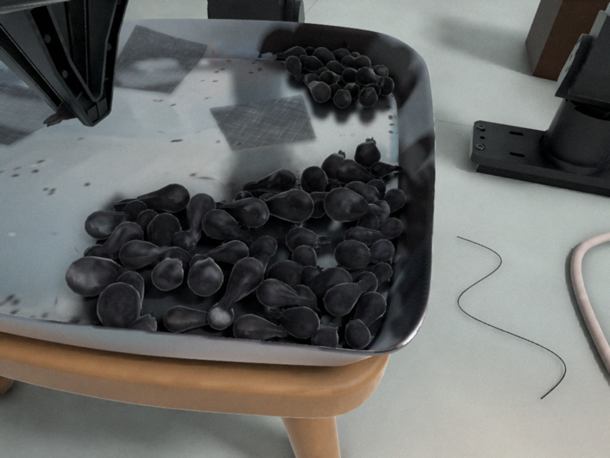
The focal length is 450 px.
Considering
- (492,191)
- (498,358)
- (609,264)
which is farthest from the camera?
(492,191)

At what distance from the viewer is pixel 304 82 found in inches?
10.61

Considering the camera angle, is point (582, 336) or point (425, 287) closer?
point (425, 287)

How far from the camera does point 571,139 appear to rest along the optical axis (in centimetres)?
43.0

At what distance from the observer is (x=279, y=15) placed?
0.406m

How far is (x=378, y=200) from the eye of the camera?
0.622ft

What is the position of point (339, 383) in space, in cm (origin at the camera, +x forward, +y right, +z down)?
(15.2, 1.2, 5.2)

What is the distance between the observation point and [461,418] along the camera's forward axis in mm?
298

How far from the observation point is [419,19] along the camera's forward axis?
2.499ft

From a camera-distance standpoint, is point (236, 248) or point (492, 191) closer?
point (236, 248)

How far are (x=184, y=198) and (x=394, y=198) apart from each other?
8.8 centimetres

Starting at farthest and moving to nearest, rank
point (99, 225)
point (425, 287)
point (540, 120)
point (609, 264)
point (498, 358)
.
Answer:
1. point (540, 120)
2. point (609, 264)
3. point (498, 358)
4. point (99, 225)
5. point (425, 287)

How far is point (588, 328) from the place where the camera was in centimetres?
34.7

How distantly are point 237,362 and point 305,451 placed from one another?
0.105 meters

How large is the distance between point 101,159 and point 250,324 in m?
0.131

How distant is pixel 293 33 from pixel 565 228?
308 mm

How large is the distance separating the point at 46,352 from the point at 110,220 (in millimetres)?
53

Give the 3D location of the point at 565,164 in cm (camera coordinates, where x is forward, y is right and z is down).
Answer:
(44.3, 25.5, -6.3)

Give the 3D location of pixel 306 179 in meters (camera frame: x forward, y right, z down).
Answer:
(0.197, 0.001, -0.021)

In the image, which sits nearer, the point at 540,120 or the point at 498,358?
the point at 498,358

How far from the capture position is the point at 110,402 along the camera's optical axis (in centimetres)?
30.1

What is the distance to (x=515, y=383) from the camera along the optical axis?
31.5 cm

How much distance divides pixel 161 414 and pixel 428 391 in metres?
0.180
